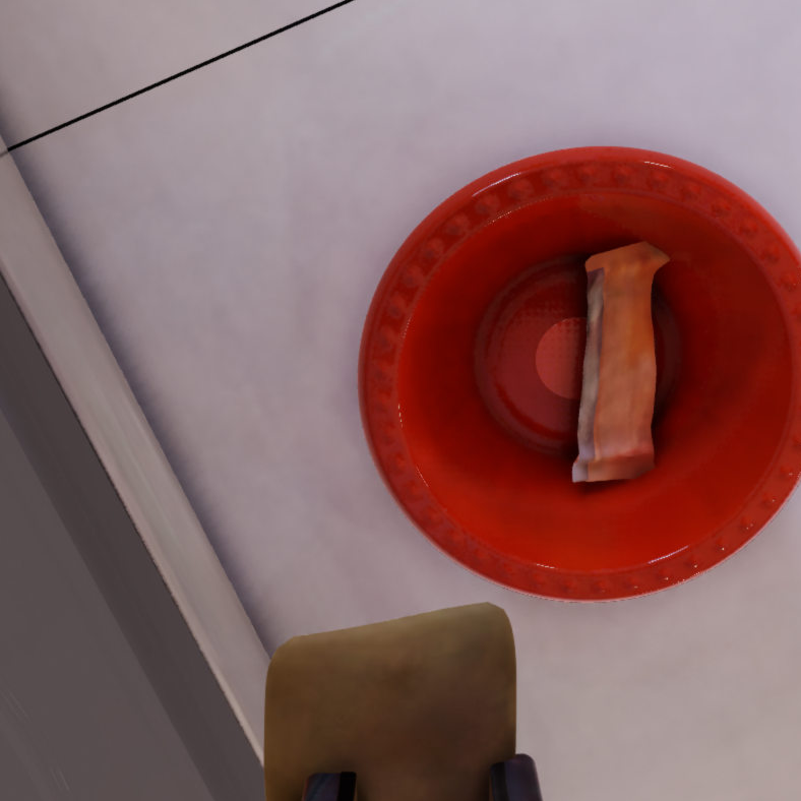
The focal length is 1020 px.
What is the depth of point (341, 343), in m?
0.373
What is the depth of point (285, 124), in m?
0.355
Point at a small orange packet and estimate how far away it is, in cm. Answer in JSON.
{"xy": [611, 317], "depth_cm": 35.4}
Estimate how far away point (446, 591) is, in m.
0.396
